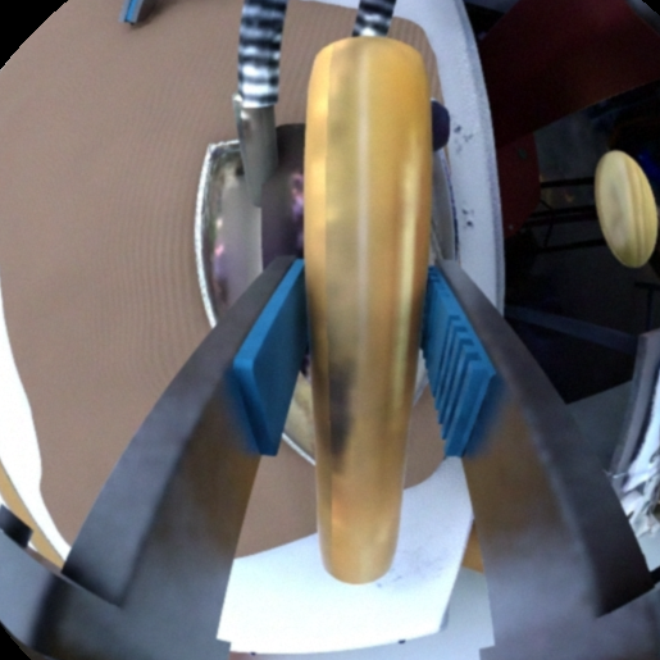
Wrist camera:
- quick q: the round wooden stool seat at (x=635, y=217) farther from cam than the iron at (x=396, y=190)?
A. No B. Yes
- B
- quick q: the point at (x=559, y=327) farther from cam than the point at (x=444, y=198)?
A. Yes B. No
- A
- quick q: the point at (x=422, y=296) farther from cam than the point at (x=186, y=287)?
A. No B. Yes
- A
- quick q: the point at (x=396, y=130) farther from cam than the point at (x=76, y=526)?
A. No B. Yes
- A
- Find the depth of the point at (x=321, y=263).
A. 6 cm B. 4 cm C. 11 cm
- A
